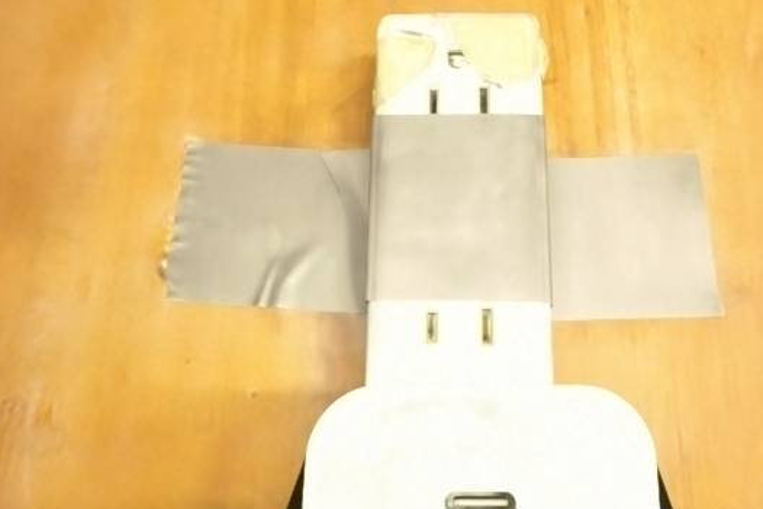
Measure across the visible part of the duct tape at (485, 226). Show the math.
True span ≈ 14.9 cm
Edge pixels: (177, 203), (707, 222)
Span in pixels = √((707 - 177)² + (222 - 203)²) = 530 px
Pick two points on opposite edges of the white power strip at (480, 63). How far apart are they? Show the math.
True span ≈ 4.4 cm
Edge pixels: (375, 63), (547, 63)
Span in pixels = 547 - 375 = 172 px
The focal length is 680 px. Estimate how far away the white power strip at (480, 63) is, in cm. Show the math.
Distance from the camera = focal length · true span / span in pixels = 680 · 4.4 / 172 = 17.4 cm
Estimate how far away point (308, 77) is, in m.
0.204
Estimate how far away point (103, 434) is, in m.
0.176
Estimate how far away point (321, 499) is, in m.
0.080
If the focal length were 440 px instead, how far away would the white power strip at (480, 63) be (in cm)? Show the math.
Distance from the camera = focal length · true span / span in pixels = 440 · 4.4 / 172 = 11.3 cm
